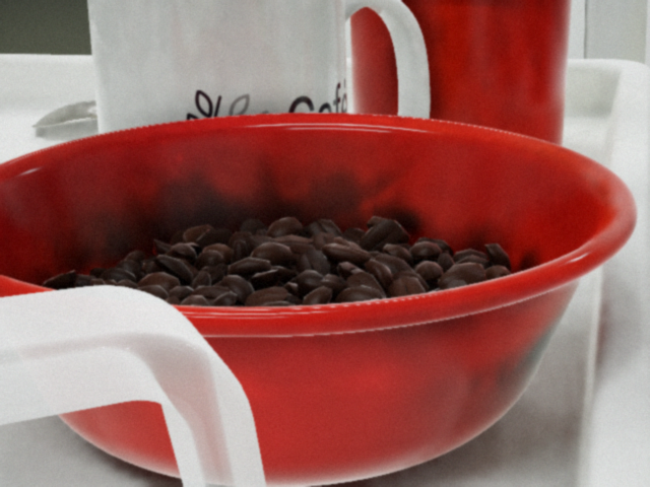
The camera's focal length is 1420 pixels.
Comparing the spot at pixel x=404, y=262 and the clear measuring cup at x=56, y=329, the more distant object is the spot at pixel x=404, y=262.
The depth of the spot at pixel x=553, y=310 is 0.30 meters.
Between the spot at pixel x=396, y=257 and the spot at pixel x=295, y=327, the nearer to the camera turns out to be the spot at pixel x=295, y=327.
